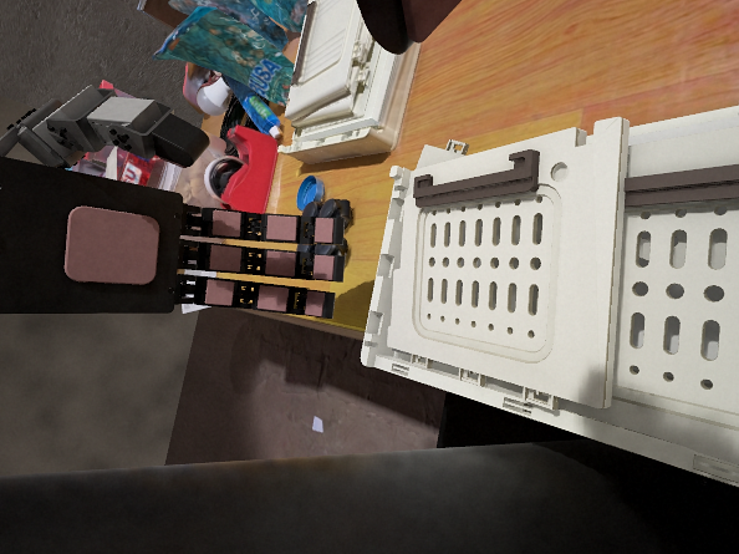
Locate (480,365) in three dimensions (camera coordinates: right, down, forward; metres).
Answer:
(0.089, 0.070, 0.342)

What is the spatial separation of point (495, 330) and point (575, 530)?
5.40 inches

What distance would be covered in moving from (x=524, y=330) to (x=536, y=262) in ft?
0.172

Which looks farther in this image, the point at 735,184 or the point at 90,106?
the point at 90,106

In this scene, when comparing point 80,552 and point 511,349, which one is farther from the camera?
point 511,349

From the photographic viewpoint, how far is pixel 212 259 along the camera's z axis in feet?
1.338

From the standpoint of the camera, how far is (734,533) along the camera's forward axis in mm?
397

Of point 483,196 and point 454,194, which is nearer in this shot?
point 483,196

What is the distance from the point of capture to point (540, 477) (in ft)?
0.950

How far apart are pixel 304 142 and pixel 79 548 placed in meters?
0.595

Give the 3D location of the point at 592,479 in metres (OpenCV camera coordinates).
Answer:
(0.168, 0.153, 0.323)

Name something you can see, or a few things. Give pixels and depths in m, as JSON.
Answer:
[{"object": "white plastic panel", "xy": [377, 82], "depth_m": 0.524}, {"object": "perforated side panel", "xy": [572, 355], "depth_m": 0.279}, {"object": "red tape dispenser", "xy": [255, 153], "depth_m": 0.793}, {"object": "teal pouch", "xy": [209, 49], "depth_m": 0.697}]

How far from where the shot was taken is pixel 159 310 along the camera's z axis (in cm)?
36.7

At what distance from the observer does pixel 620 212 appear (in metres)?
0.265

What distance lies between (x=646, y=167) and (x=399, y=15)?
230 mm

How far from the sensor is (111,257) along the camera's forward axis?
33.3cm

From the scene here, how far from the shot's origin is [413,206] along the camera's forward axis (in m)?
0.416

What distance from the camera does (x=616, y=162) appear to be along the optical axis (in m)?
0.263
